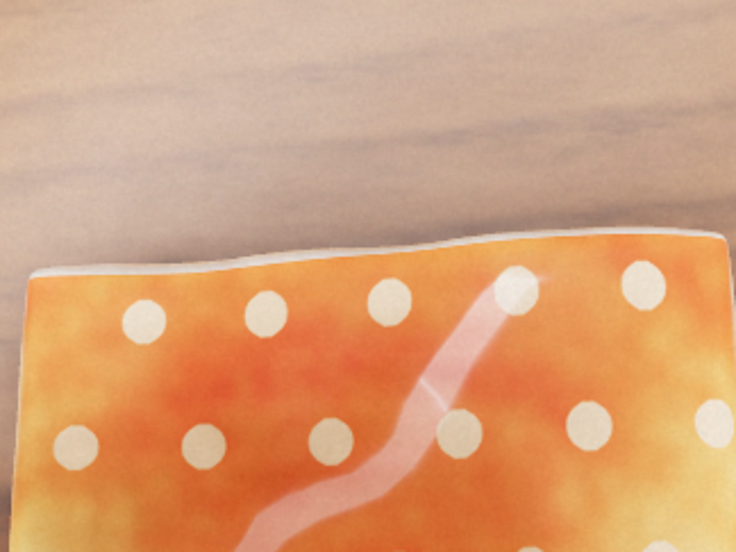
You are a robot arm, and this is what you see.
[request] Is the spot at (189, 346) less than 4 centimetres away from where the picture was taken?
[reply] no
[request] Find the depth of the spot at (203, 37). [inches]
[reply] 5
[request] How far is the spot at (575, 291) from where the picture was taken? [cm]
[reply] 9
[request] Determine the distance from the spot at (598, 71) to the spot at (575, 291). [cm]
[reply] 4
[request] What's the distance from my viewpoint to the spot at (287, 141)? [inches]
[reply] 5
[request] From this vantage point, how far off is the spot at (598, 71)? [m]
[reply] 0.12
